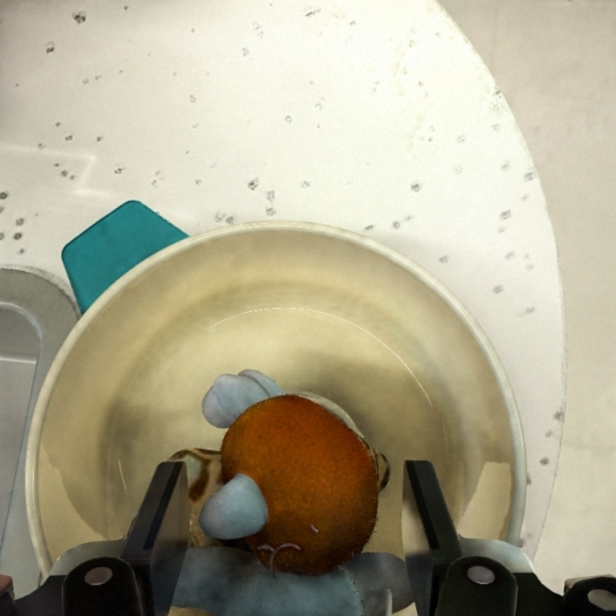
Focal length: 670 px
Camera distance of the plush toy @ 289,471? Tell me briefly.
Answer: The plush toy @ 289,471 appears at a camera distance of 150 mm.
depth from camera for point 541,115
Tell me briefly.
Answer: The range from the camera to point 541,115 is 883 mm.
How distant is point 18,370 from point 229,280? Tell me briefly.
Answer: In the real scene, point 229,280 and point 18,370 are separated by 138 mm, point to point.
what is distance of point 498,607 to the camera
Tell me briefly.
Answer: Measured from the camera, point 498,607 is 105 mm away.
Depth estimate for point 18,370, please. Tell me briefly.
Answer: In this image, the depth of point 18,370 is roughly 297 mm.
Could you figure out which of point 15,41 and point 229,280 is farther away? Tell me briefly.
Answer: Comparing point 15,41 with point 229,280, the object at greater depth is point 15,41.
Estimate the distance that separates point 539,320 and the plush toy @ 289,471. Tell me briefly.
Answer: As the crow flies, point 539,320 to the plush toy @ 289,471 is 125 mm.
